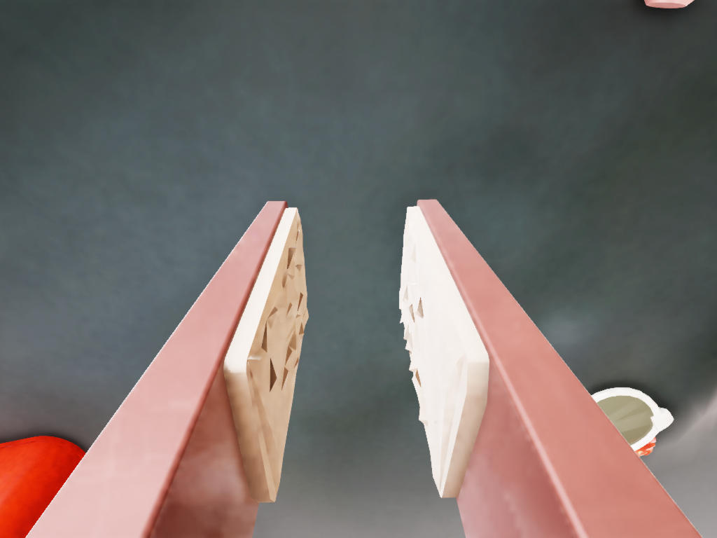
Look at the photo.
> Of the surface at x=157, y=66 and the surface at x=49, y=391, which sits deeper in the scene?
the surface at x=49, y=391
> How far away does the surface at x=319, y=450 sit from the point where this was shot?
22.5 centimeters
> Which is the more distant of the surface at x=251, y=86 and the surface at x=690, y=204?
the surface at x=690, y=204
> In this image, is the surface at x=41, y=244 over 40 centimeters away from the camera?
no
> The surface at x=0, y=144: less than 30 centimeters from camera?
yes
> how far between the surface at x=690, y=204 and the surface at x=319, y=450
22.3 centimeters
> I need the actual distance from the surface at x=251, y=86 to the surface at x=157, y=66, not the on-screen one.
2.9 centimeters
